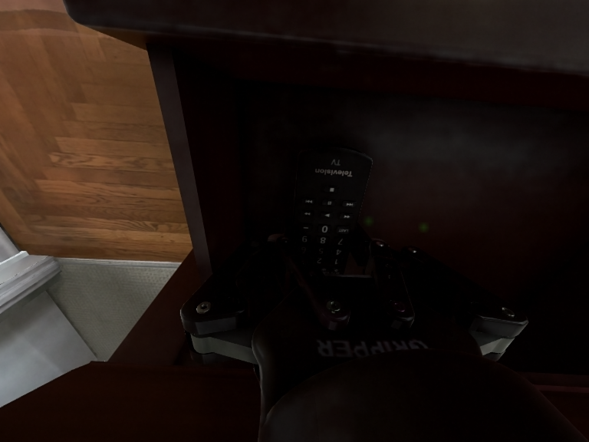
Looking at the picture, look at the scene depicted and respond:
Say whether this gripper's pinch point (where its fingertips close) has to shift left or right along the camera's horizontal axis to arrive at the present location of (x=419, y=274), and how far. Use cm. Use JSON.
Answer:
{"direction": "right", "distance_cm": 5.8}

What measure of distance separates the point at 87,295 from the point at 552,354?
63.67 inches

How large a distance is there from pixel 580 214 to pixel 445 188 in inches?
5.17

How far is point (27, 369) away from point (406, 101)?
1797 millimetres

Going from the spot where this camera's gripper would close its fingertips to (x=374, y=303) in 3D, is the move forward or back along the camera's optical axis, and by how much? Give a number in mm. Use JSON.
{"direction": "back", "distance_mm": 88}

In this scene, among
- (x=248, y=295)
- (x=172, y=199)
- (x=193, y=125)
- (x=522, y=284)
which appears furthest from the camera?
(x=172, y=199)

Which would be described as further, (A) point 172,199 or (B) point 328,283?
(A) point 172,199

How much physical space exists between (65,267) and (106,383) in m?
1.31

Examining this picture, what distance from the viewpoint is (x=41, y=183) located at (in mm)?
732

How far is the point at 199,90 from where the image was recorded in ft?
0.28

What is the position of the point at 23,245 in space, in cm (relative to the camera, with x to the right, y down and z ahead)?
(-122.4, 11.3, 87.9)

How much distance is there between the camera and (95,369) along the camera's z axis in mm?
104

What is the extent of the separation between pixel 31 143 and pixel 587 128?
1238 mm

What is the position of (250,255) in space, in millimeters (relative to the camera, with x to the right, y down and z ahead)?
(-24, 18, 104)

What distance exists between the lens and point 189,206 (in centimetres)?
9.2

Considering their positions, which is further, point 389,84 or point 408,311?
point 389,84

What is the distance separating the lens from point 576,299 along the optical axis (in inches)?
7.67

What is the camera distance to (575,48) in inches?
2.00

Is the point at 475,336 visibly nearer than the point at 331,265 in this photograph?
Yes

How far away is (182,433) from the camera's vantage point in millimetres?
79

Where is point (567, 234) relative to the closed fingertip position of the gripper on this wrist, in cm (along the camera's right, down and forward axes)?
(23.9, 0.7, 1.4)

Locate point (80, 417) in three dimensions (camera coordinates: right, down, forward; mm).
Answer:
(-90, 82, 82)

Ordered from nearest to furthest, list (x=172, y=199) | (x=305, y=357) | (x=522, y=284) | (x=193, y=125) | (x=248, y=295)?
(x=305, y=357), (x=193, y=125), (x=248, y=295), (x=522, y=284), (x=172, y=199)

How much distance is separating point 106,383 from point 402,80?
7.91 inches

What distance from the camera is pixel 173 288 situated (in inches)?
6.36

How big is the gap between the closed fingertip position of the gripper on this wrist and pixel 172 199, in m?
0.77

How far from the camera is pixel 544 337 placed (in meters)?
0.22
